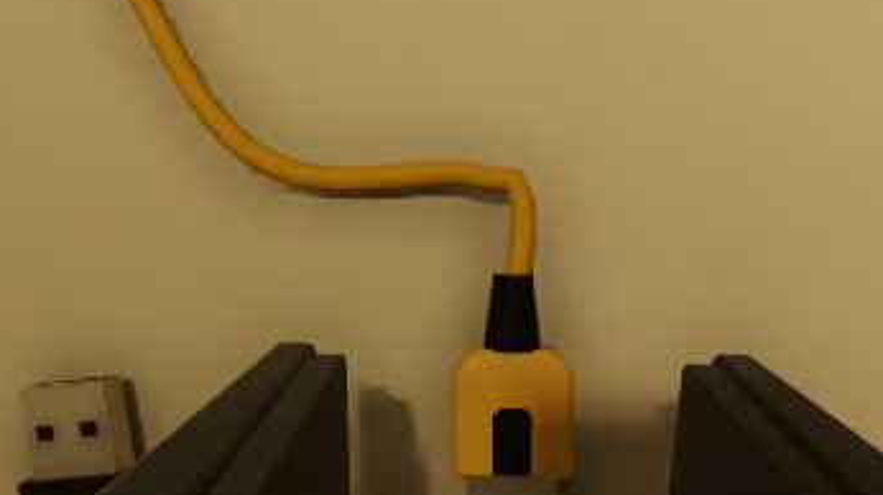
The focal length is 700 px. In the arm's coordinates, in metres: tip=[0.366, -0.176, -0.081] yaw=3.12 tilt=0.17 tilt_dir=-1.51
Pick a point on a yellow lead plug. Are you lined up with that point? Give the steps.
Yellow lead plug: pixel (519, 429)
Where the gripper would land: (506, 418)
Gap right in the image ≈ 0.001 m
Gap up in the image ≈ -0.001 m
Image right, in the arm's axes = (cos(yaw), sin(yaw)) = (cos(3.12), sin(3.12)) = (-1.000, 0.022)
Image up, in the arm's axes = (-sin(yaw), cos(yaw)) = (-0.022, -1.000)
Move = gap right × image right + gap up × image up = 0.001 × (-1.000, 0.022) + (-0.001) × (-0.022, -1.000) = (-0.001, 0.001) m
Target = tip + move = (0.366, -0.176) + (-0.001, 0.001) = (0.365, -0.175) m
Distance to move = √((-0.001)² + 0.001²) = 0.001 m
Lined up (within 0.02 m)? 0.001 < 0.02, so yes
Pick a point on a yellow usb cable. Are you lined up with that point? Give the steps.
Yellow usb cable: pixel (317, 182)
Where the gripper would land: (506, 418)
Gap right in the image ≈ -0.026 m
Gap up in the image ≈ 0.029 m
Image right, in the arm's axes = (cos(yaw), sin(yaw)) = (cos(3.12), sin(3.12)) = (-1.000, 0.022)
Image up, in the arm's axes = (-sin(yaw), cos(yaw)) = (-0.022, -1.000)
Move = gap right × image right + gap up × image up = -0.026 × (-1.000, 0.022) + 0.029 × (-0.022, -1.000) = (0.025, -0.030) m
Target = tip + move = (0.366, -0.176) + (0.025, -0.030) = (0.391, -0.206) m
Distance to move = √(0.025² + (-0.030)²) = 0.039 m
Lined up (within 0.02 m)? 0.039 ≥ 0.02, so no
